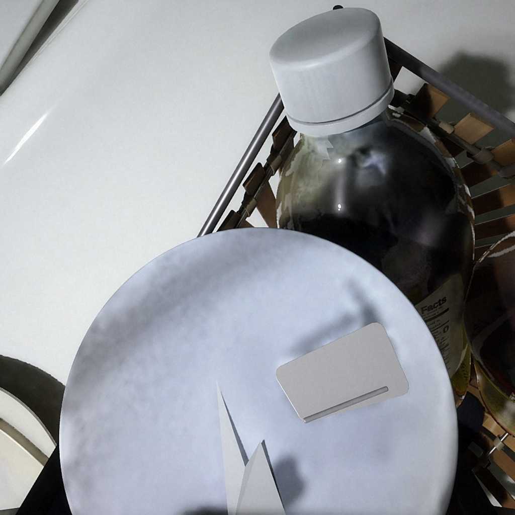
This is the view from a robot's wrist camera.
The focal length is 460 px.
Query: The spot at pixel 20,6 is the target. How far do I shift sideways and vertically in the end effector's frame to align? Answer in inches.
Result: left by 4.9, up by 5.3
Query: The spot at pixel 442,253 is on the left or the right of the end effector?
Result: right
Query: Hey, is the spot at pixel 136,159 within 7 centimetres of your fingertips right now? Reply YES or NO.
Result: NO
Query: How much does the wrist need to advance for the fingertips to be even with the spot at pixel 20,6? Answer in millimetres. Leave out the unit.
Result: 155
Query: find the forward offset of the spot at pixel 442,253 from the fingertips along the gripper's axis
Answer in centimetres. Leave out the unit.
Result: 1.5
